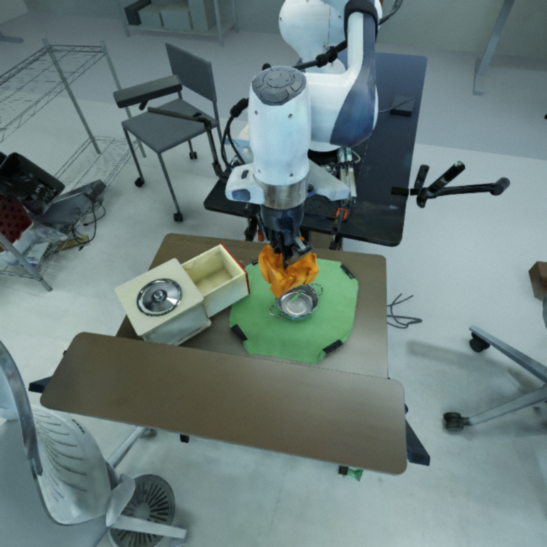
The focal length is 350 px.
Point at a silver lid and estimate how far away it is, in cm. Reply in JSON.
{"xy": [164, 288], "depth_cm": 77.2}
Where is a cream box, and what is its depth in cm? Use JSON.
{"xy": [216, 270], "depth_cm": 91.7}
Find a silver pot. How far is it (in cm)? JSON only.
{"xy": [302, 311], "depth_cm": 85.0}
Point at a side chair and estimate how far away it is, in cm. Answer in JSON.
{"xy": [163, 132], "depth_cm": 187.4}
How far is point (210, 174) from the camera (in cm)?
238.2
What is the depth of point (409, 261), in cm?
185.1
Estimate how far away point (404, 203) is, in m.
1.054
